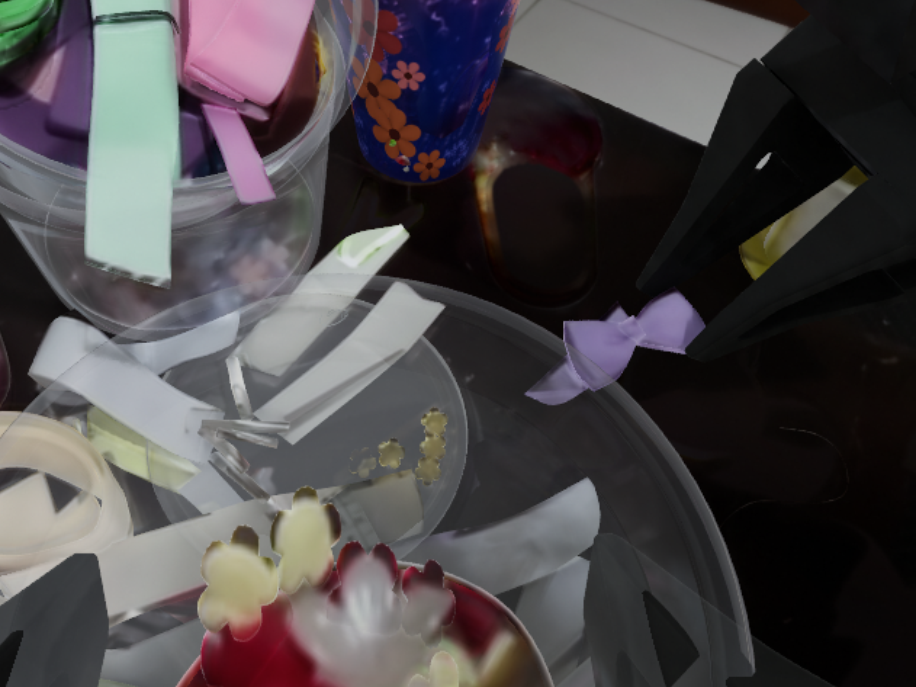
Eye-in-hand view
Where is the pink ribbon hank at 269,9 left-right relative to the gripper fingers, and how far in centimetres?
Around 2.9 cm to the left.

Where is the mint ribbon hank at 137,77 left-right relative to the gripper fingers, and how far in centimetres?
Around 6.7 cm to the left.

How far must you still advance to be level with the pink ribbon hank at 269,9 in centimetres?
Roughly 20.2 cm.

What is the projected distance from the fingertips to the mint ribbon hank at 137,77 along the approach direction in centimetres?
Roughly 17.9 cm ahead of the tips.

